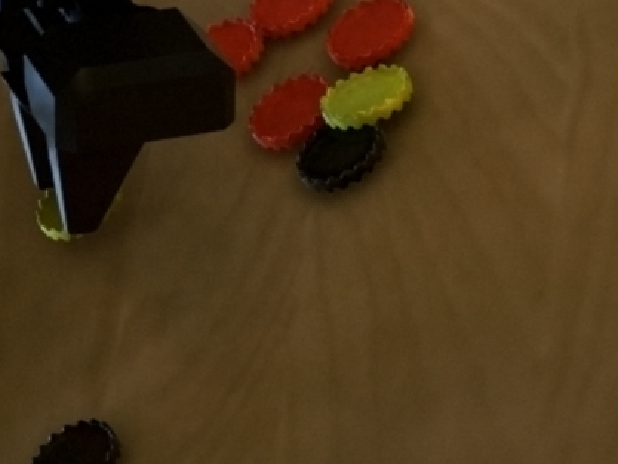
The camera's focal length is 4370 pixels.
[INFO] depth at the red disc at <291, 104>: 1.52 metres.
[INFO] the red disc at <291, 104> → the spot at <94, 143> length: 0.13 metres.
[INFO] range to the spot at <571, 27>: 1.48 metres.
